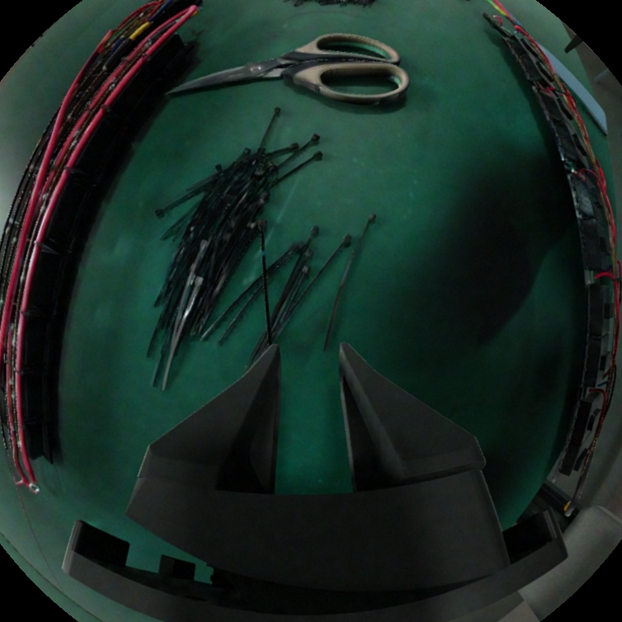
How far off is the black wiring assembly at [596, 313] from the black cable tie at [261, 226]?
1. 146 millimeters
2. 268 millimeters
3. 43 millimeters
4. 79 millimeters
2
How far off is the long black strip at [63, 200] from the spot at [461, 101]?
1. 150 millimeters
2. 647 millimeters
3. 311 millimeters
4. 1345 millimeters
3
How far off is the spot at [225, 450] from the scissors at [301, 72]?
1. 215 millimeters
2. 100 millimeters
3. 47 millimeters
1
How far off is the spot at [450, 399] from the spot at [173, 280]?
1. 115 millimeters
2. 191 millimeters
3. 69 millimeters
2
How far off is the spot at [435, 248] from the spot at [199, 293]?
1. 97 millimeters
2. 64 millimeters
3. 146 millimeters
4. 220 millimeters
3
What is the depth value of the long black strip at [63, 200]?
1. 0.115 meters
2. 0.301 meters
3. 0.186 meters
1
